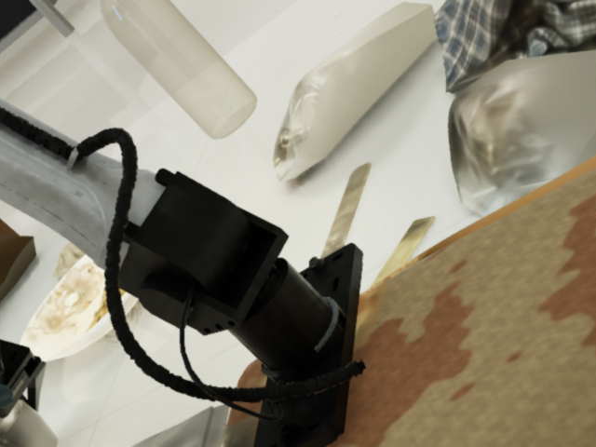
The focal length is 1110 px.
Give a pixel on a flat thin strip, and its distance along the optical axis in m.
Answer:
[348,207], 1.078 m

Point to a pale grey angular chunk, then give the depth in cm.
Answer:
[397,47], 120.4 cm

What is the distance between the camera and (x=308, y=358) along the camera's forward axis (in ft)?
2.45

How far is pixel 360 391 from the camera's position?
724 millimetres

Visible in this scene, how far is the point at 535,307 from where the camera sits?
2.168ft

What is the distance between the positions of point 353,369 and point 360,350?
6.4 centimetres

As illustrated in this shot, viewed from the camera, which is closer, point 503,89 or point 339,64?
point 503,89

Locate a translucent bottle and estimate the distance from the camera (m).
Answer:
[229, 98], 1.477 m

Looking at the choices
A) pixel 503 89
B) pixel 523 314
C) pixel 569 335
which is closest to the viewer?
pixel 569 335

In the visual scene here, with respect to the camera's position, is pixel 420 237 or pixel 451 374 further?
pixel 420 237

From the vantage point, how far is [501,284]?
0.70m

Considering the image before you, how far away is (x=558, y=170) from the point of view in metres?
0.84

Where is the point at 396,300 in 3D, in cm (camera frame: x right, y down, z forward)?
(6.8, 5.3, 77.4)

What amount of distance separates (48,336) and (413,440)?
0.80 m

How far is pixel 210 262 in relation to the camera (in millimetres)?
725

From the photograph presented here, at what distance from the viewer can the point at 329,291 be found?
816 millimetres

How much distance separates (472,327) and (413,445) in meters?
0.09

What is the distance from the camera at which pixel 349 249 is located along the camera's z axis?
84.2cm

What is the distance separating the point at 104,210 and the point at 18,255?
1002 mm

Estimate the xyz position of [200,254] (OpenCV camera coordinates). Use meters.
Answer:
(-0.063, 0.020, 0.721)
